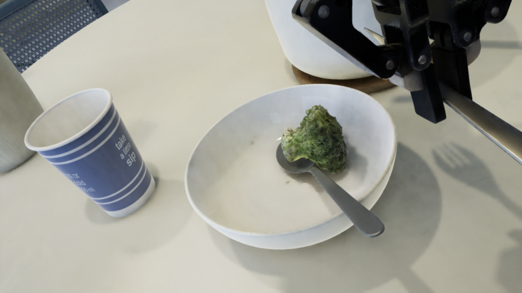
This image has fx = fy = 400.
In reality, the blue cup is 0.07 m wide.
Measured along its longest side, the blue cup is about 0.13 m.
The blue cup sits 0.41 m from the camera.
